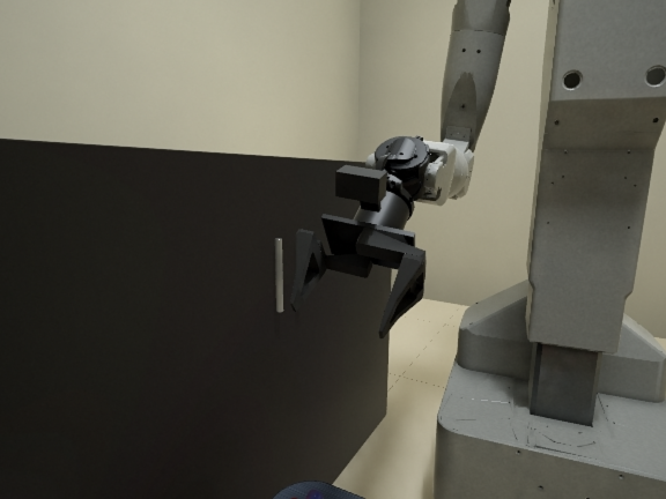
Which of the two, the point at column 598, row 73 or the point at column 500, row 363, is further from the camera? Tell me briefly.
The point at column 500, row 363.
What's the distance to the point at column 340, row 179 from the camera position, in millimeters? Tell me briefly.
Around 365 mm.
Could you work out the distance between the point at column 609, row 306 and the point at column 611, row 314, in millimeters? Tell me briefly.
Just about 16 mm.
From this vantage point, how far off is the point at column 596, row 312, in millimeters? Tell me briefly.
I'd say 737 mm.
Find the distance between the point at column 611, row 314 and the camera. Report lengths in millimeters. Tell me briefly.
Close to 727 mm.
